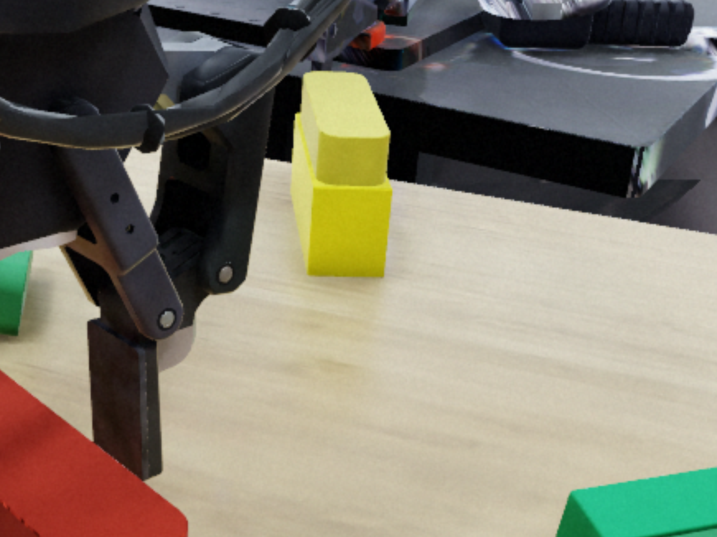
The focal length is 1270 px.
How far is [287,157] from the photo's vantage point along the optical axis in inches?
34.29

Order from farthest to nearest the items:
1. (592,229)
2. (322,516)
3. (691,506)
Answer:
(592,229)
(322,516)
(691,506)

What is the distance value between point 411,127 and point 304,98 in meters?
0.147

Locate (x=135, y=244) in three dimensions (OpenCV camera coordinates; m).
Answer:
(-0.049, -0.005, 0.279)

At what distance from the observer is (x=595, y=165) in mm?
658

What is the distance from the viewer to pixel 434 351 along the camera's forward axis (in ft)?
1.514

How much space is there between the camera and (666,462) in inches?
15.97

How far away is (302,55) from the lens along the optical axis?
0.263m

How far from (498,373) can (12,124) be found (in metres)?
0.286

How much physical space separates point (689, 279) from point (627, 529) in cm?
24.5

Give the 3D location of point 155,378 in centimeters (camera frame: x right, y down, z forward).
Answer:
(-4.9, 2.6, 30.6)

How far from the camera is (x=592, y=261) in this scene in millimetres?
550

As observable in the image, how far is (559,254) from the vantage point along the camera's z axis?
554 millimetres

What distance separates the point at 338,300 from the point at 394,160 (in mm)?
815

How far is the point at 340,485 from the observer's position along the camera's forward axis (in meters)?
0.378

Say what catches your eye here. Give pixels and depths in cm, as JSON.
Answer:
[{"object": "yellow block", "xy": [351, 129], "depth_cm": 50.1}]

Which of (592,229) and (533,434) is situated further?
(592,229)

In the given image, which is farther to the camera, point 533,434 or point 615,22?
point 615,22
